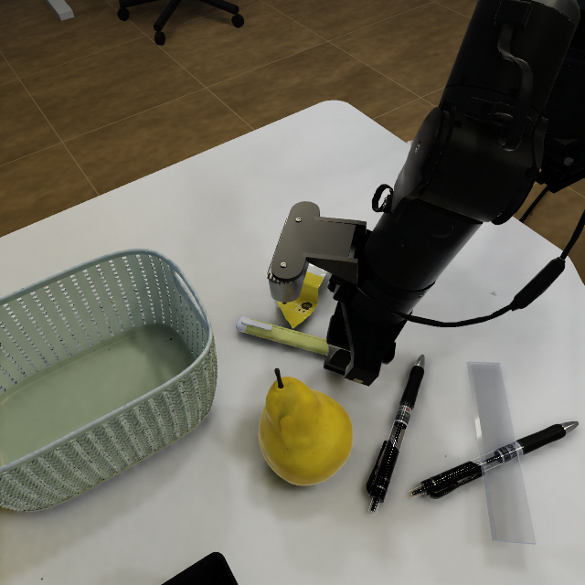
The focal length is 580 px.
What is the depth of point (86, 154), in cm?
207.5
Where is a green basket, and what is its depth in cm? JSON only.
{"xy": [147, 397], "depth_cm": 39.8}
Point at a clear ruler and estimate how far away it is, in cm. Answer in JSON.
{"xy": [511, 495], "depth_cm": 41.2}
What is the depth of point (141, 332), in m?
0.552
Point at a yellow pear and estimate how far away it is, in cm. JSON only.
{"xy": [292, 413], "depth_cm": 40.1}
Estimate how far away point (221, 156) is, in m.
0.738
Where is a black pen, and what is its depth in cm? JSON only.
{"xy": [378, 494], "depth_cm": 42.5}
